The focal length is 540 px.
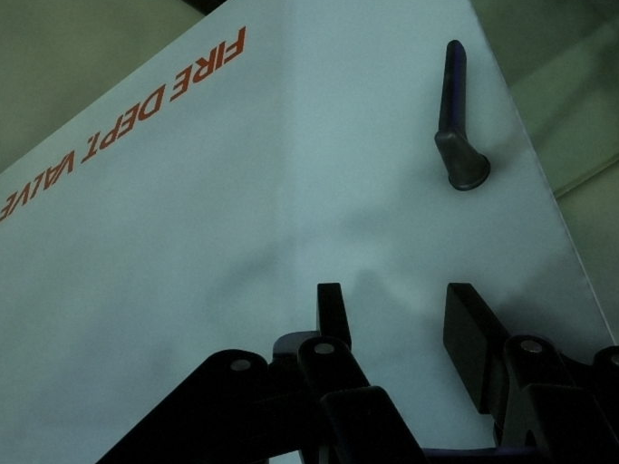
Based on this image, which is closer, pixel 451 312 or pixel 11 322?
pixel 451 312

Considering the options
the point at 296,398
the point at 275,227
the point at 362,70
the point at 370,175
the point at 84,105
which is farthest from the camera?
the point at 84,105

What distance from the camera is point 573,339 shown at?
0.494ft

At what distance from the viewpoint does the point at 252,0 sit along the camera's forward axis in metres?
0.447

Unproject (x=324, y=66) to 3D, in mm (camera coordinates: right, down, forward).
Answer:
(9, -98, 316)

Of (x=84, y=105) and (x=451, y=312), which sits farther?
(x=84, y=105)

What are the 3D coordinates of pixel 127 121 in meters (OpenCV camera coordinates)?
(-0.158, -0.096, 0.476)

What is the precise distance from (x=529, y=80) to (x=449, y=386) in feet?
3.534

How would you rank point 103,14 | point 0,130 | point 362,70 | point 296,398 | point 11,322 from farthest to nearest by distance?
point 103,14, point 0,130, point 11,322, point 362,70, point 296,398

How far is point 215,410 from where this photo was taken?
10.2 cm

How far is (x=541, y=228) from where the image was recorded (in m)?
0.174

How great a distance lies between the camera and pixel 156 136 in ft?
1.371

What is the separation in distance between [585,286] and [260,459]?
0.340 ft

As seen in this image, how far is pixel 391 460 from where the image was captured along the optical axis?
0.272ft

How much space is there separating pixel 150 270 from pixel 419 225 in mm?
173

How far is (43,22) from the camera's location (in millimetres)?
980

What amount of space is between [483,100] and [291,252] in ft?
0.348

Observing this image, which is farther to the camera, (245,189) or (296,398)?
(245,189)

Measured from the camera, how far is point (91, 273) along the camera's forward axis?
0.362m

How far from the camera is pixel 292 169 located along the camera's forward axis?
0.281 meters

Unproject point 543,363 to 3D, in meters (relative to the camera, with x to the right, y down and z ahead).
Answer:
(0.051, 0.029, 0.117)

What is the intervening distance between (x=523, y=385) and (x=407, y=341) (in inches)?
2.98

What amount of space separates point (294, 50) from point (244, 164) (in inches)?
3.65
